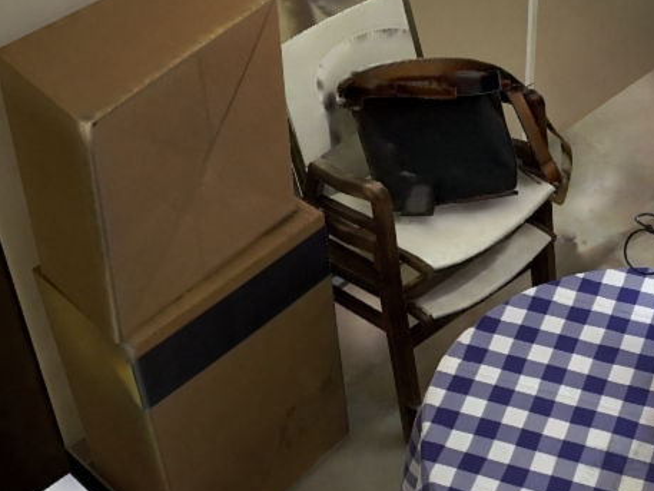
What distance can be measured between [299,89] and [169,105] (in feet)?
2.505

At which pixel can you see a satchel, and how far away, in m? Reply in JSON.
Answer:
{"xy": [414, 110], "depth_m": 3.198}

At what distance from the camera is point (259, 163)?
2.752 m

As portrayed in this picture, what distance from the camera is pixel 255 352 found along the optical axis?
9.676 feet

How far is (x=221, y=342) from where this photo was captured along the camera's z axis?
111.92 inches

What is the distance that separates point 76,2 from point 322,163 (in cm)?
67.0

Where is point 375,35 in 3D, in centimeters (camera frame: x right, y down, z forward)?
(12.1, -52.2, 327.6)

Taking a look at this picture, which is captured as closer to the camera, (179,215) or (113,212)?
(113,212)

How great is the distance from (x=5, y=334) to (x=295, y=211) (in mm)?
716

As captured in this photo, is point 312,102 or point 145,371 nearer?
point 145,371

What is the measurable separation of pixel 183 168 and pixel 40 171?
272mm

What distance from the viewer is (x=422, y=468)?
2.392 m

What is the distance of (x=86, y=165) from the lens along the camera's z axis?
2.354 metres

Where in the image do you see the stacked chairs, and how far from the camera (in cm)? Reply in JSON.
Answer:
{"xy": [475, 284], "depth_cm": 321.1}

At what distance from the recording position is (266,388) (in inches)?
119.74

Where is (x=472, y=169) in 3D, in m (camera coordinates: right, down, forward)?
(0.352, -0.183, 3.168)

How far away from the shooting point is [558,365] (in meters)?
2.546

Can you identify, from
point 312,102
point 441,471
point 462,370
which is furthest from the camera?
point 312,102

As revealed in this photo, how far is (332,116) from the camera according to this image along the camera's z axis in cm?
325.8
